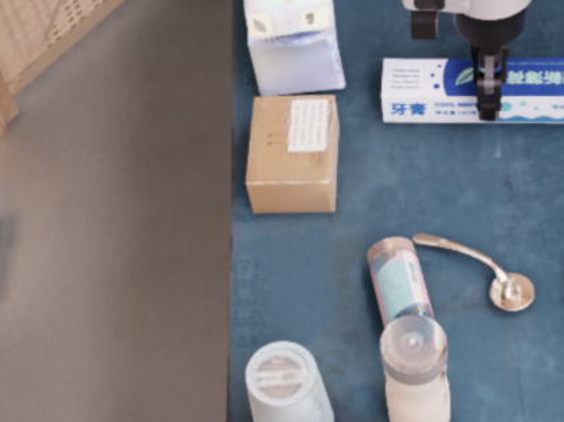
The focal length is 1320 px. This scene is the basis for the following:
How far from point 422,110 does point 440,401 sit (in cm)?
37.7

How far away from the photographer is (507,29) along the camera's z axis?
1.317 metres

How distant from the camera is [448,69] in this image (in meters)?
1.444

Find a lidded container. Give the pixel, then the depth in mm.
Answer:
(273, 367), 1200 mm

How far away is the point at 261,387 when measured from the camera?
3.905 feet

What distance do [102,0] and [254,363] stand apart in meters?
1.528

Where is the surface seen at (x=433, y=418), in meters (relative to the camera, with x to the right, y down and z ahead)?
(0.139, 0.191, 1.211)

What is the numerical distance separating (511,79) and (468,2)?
0.555 feet

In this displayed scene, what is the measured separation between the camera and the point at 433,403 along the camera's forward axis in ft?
3.911

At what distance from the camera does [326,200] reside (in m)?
1.396

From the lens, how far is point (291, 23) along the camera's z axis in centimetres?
143.9

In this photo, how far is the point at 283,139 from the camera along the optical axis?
1.404 meters

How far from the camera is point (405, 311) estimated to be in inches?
50.27

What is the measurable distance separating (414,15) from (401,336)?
1.124ft

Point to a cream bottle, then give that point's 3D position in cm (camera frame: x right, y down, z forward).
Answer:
(430, 406), at (13.5, 17.7, 119.3)

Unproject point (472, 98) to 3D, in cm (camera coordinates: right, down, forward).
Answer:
(20.5, -12.2, 142.0)

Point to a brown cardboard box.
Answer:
(287,144)
